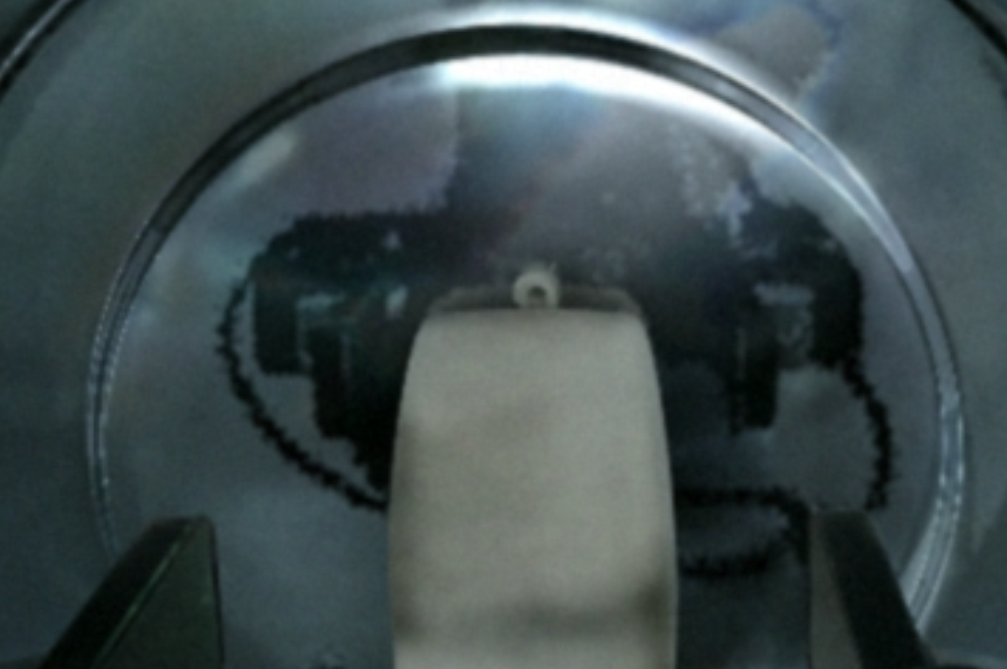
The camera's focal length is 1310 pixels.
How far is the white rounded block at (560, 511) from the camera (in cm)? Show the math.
Physical span ~ 3.5 cm
Endpoints: (388, 511), (671, 511)
Span in pixels = 671 - 388 = 283 px
Distance from the camera = focal length * physical span / span in pixels = 1310 * 3.5 / 283 = 16.2 cm
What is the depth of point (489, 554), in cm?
15.9
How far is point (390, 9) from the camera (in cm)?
18.4
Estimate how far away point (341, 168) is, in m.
0.186
